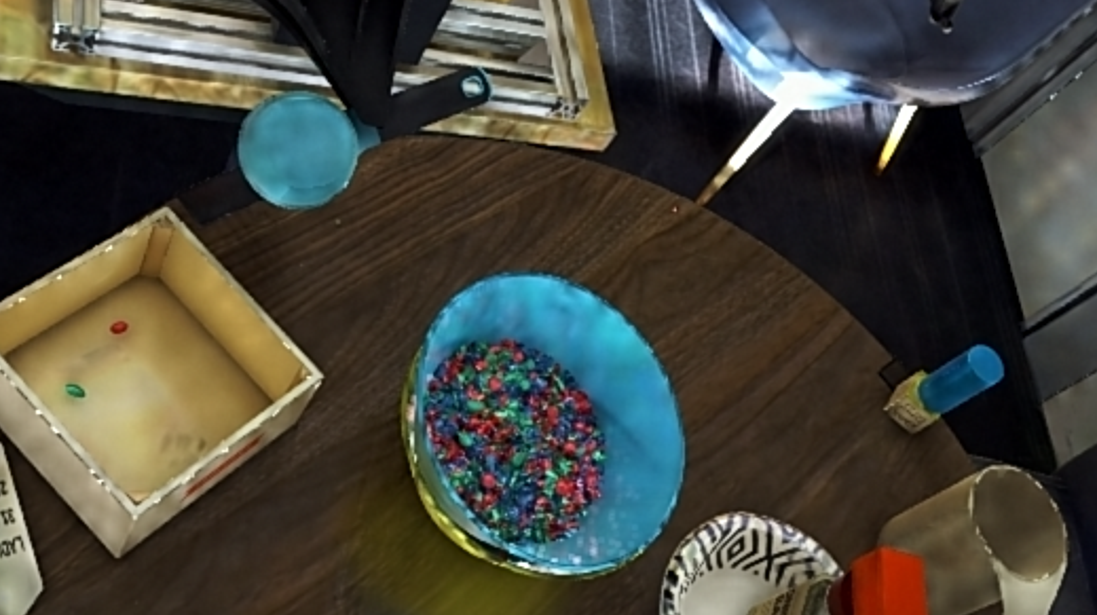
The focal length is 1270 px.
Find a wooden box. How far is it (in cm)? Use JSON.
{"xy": [233, 387], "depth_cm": 73.7}
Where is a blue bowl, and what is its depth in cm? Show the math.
Location: (624, 389)
Edge pixels: (548, 275), (548, 567)
Span in the image = 567 - 275 = 292 px
Real span ≈ 17.3 cm
Distance = focal length × real span / span in the image = 1270 × 17.3 / 292 = 75.2 cm
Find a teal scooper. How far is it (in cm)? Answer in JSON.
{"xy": [296, 125], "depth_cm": 63.9}
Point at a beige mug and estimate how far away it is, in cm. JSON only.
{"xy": [986, 531], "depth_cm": 88.1}
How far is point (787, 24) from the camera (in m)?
2.32
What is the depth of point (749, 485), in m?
0.87
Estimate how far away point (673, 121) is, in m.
2.54
